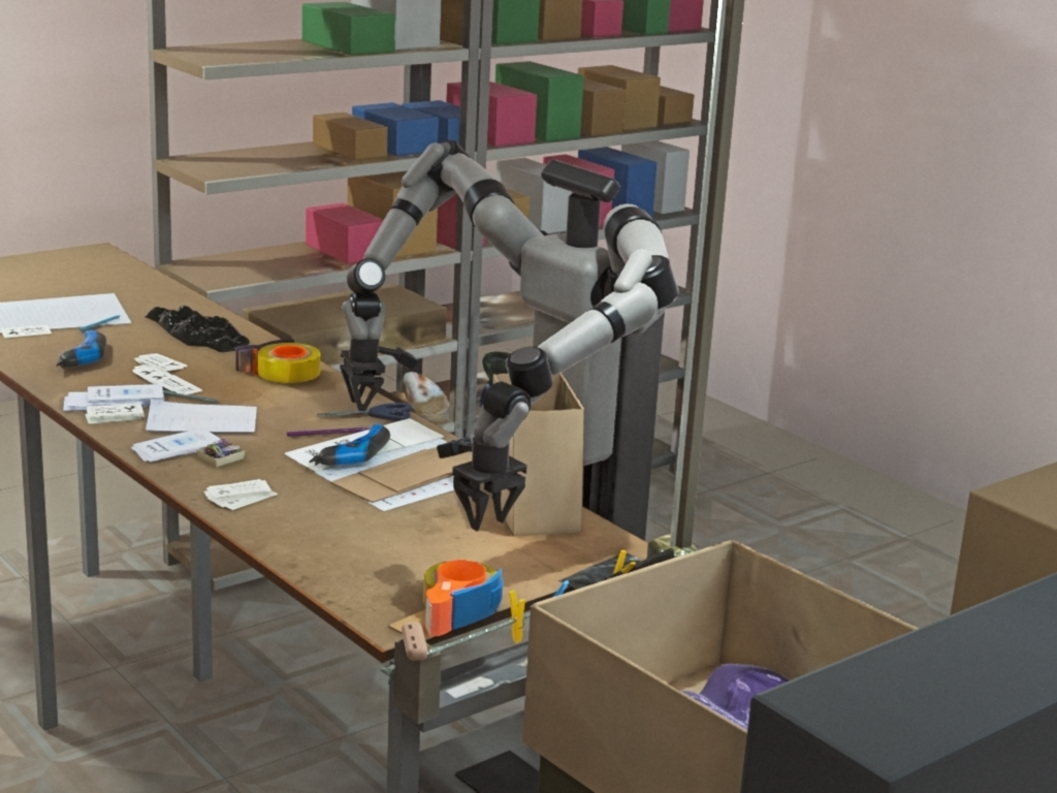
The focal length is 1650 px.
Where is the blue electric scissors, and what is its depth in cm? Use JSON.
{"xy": [374, 439], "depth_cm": 308.6}
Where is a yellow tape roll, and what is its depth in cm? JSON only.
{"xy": [294, 368], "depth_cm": 341.4}
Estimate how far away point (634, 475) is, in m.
3.250
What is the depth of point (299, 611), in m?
4.417
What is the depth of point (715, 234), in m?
2.502
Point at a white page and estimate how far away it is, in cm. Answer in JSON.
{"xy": [63, 311], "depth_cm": 378.5}
